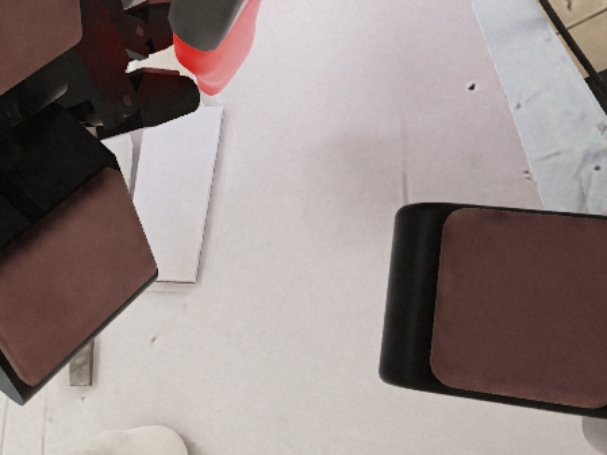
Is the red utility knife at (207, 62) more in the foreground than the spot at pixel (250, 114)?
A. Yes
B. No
A
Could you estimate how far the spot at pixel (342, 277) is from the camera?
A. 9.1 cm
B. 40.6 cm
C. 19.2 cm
B
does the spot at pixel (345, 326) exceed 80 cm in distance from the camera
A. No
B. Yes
A
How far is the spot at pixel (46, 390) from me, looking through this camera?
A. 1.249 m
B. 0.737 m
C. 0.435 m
C
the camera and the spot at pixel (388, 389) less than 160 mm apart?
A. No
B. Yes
A
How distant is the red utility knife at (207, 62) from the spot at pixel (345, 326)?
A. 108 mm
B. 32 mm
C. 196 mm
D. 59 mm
C
